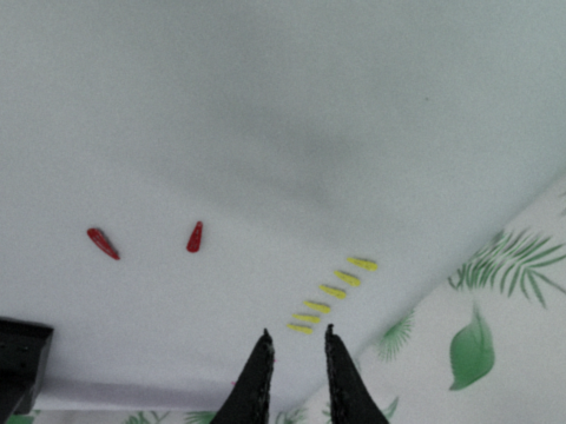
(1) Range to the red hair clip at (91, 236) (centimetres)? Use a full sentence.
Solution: The distance between the lens and the red hair clip at (91, 236) is 26.7 cm.
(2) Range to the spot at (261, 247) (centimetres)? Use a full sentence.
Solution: The distance between the lens and the spot at (261, 247) is 29.5 cm.
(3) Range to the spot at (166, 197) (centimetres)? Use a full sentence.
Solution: The distance between the lens and the spot at (166, 197) is 25.2 cm.
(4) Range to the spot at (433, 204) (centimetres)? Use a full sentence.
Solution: The distance between the lens and the spot at (433, 204) is 27.5 cm.
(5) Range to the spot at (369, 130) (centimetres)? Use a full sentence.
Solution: The distance between the lens and the spot at (369, 130) is 22.5 cm.
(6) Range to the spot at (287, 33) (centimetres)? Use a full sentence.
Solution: The distance between the lens and the spot at (287, 33) is 18.3 cm.
